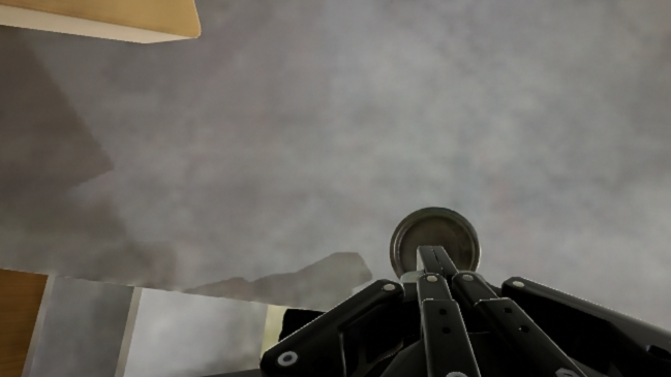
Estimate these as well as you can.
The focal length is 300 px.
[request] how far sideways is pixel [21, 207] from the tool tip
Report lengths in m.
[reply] left 0.387 m
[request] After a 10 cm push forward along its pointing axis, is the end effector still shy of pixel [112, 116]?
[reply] yep
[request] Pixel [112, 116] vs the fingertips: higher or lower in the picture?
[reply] higher
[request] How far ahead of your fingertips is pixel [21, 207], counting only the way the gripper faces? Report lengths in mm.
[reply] 159 mm
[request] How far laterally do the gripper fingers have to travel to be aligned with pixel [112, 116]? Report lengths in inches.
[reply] left 11.4 in
